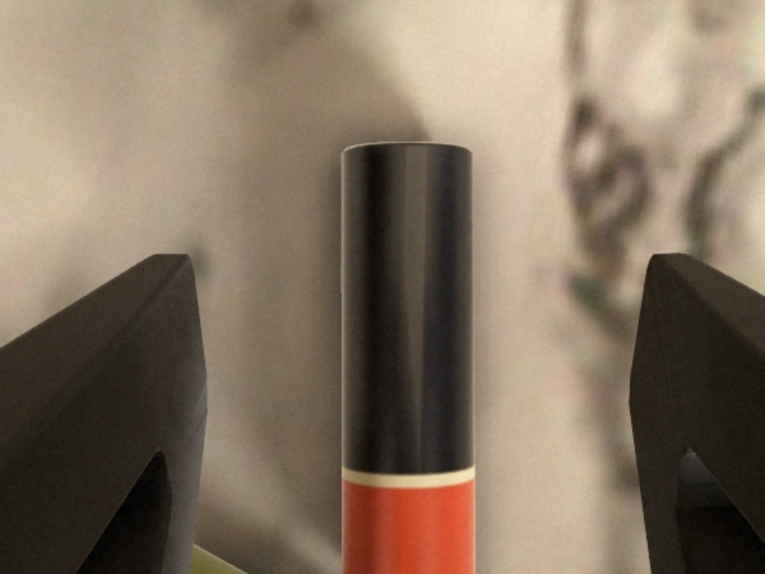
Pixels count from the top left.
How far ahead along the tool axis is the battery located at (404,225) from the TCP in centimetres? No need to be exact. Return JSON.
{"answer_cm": 3}

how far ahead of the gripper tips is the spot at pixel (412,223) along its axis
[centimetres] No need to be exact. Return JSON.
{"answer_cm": 3}

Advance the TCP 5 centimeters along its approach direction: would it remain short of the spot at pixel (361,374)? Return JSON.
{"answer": false}

